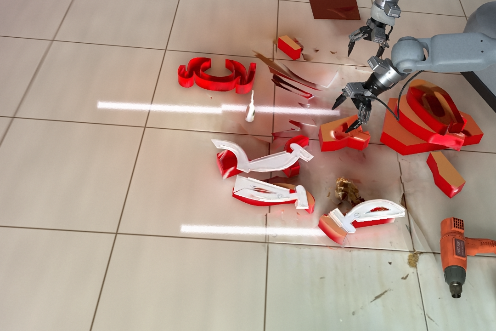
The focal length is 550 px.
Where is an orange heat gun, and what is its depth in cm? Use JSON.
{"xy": [457, 244], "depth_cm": 148.5}
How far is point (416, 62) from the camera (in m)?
1.586
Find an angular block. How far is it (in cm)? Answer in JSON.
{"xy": [454, 183], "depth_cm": 167.5}
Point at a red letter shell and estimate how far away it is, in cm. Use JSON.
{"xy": [189, 78], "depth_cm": 189.6}
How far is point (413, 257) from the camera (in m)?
1.531
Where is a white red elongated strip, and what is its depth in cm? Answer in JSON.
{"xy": [242, 183], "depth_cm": 159.7}
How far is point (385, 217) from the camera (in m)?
1.557
